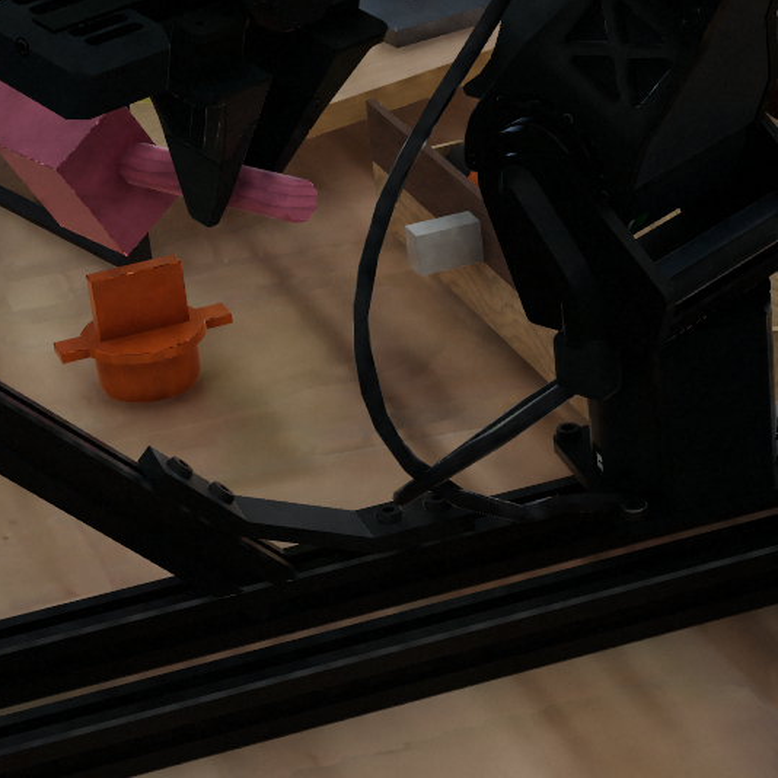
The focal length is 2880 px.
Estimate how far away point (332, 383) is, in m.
1.04
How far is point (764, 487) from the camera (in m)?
0.86
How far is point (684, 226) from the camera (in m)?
0.88
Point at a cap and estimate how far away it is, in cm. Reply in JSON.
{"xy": [149, 344], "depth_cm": 104.0}
